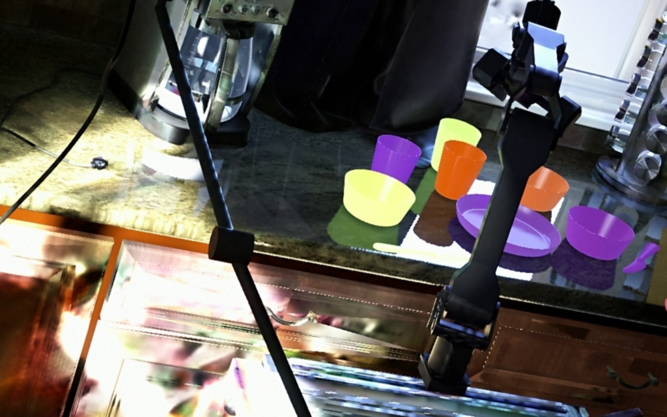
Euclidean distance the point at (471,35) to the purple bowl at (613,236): 0.44 m
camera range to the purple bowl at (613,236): 2.97 m
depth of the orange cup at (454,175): 2.91 m
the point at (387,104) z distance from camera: 3.04 m
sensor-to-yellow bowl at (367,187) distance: 2.82 m
